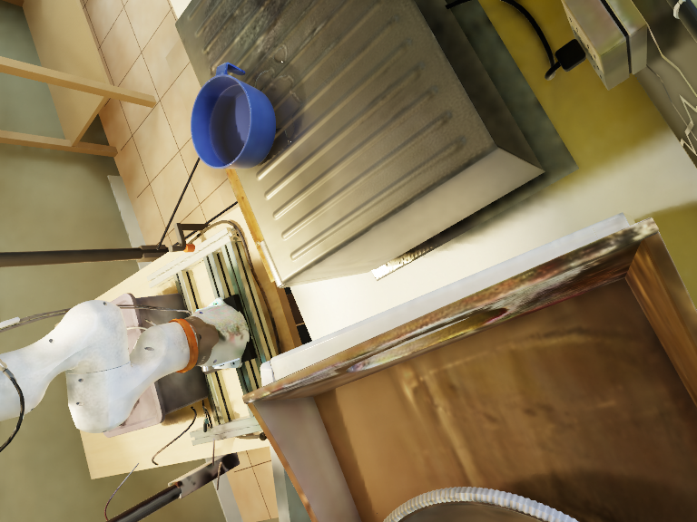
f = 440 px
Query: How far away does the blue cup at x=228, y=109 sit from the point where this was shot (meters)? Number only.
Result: 0.539
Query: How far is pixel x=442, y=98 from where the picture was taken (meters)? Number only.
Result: 0.410
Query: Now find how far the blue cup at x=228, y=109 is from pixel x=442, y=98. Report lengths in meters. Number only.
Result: 0.272
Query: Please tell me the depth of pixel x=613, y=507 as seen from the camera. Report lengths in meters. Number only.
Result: 0.304
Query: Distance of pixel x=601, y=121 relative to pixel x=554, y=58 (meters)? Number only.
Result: 0.107
